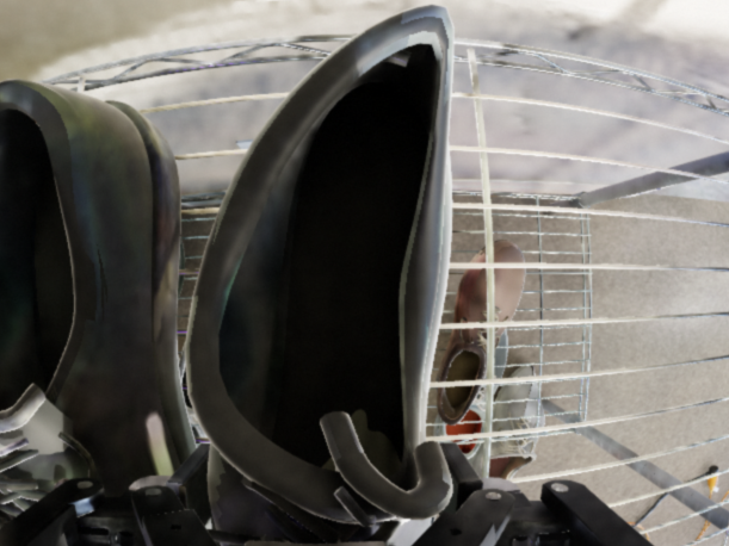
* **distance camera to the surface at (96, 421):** 0.14m
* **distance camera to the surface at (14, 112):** 0.12m
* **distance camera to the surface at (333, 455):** 0.09m
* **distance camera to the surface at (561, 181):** 0.75m
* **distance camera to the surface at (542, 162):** 0.62m
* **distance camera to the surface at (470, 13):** 0.24m
